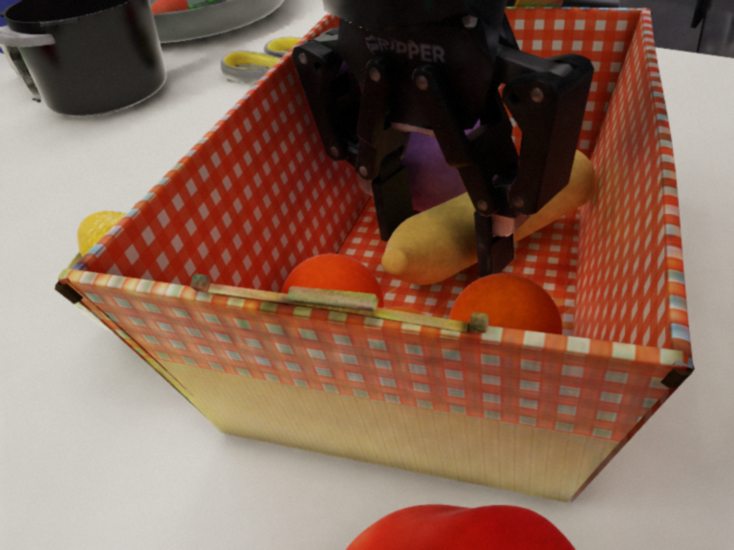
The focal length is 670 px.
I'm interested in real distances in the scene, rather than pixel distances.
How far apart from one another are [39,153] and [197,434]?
0.34 meters

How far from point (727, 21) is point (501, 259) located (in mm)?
1868

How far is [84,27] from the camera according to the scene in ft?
1.68

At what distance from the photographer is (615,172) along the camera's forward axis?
0.979 feet

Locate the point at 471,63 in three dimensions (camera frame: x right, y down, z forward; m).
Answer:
(0.039, -0.080, 0.251)

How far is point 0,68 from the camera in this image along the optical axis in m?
0.69

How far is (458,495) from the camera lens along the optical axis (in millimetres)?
245

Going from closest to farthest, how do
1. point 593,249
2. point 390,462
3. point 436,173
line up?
point 390,462, point 593,249, point 436,173

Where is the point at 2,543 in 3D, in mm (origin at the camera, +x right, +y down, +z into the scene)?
(-135, 100, 247)

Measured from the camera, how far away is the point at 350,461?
0.26m

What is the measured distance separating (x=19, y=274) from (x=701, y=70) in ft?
1.66

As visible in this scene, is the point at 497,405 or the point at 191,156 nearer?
the point at 497,405

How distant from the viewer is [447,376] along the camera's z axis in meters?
0.19

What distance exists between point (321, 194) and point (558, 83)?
0.16 m

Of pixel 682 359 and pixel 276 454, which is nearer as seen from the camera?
pixel 682 359

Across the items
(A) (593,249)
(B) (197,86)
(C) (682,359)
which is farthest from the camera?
(B) (197,86)

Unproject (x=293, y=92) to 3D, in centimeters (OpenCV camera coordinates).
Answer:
(-3.7, -9.3, 34.0)

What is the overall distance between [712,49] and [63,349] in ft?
6.57

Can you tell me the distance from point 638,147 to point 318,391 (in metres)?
0.16

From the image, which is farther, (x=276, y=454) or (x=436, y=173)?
(x=436, y=173)

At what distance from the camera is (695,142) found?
430 mm

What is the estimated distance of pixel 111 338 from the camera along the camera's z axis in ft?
1.09

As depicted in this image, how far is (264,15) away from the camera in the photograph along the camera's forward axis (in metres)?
0.71
